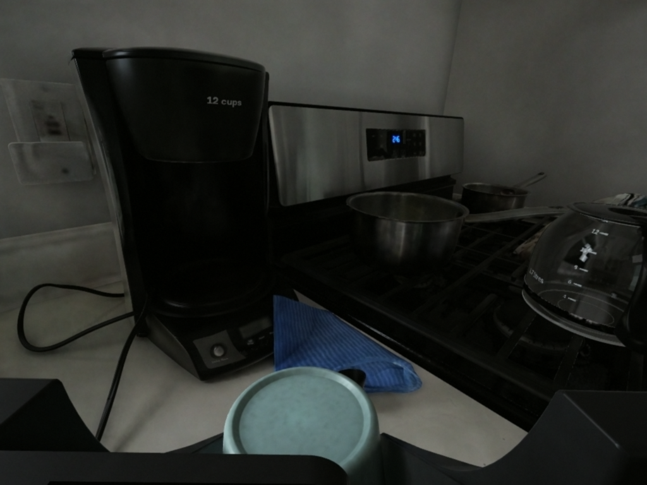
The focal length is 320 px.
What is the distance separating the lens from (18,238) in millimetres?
431

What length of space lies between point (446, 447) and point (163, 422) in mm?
249

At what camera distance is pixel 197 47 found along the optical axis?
20.59 inches

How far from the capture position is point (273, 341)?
1.177ft

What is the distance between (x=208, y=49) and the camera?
0.535m

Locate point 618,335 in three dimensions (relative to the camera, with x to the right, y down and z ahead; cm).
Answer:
(30.9, 9.7, 33.0)

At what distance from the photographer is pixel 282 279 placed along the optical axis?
442mm

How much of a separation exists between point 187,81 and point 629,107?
104.0 cm

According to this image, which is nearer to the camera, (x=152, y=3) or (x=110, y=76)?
(x=110, y=76)

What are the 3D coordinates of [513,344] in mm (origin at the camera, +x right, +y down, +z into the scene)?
(209, 112, 346)

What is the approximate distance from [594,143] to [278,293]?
0.965m

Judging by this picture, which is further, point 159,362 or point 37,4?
point 37,4

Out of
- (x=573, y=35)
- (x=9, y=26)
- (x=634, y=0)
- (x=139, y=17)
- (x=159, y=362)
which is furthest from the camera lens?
(x=573, y=35)

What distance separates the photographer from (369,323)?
429 mm

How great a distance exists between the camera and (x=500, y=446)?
0.274 meters

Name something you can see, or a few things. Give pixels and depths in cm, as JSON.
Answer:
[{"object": "black coffee maker", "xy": [158, 105], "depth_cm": 28.0}, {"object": "black power cord", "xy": [136, 326], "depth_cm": 33.1}, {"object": "silver saucepan", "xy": [411, 225], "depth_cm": 43.7}, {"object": "stove", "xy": [398, 314], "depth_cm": 39.3}]

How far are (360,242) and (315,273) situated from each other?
85mm

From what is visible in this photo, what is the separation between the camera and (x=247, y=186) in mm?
440
